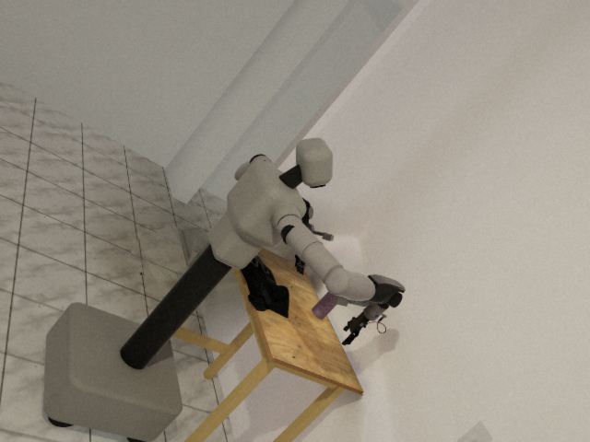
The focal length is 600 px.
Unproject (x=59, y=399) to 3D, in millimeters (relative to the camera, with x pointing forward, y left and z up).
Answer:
(2240, 879, -665)

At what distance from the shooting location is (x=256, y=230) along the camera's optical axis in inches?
85.49

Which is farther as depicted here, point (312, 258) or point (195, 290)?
point (195, 290)

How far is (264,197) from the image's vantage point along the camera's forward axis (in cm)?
212.2

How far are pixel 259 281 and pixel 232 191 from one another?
1.508ft

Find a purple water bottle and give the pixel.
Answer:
[330, 301]

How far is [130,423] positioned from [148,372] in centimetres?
21.6

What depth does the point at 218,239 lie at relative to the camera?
2268 mm

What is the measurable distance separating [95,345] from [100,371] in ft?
0.44

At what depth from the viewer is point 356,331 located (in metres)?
2.24

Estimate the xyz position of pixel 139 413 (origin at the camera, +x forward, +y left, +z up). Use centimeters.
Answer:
(239.0, 61.8, -76.9)

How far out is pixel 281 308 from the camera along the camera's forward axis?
2502 millimetres

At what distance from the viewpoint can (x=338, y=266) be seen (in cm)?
191.1

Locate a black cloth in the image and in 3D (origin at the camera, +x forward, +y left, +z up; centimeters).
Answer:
(254, 281), at (253.8, 16.9, -25.5)

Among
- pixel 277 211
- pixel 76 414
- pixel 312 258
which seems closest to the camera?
pixel 312 258

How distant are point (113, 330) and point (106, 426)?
40.4 centimetres

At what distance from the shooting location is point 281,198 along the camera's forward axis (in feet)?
6.99

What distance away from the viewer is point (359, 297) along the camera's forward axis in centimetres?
194.5

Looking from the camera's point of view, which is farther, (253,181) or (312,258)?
(253,181)
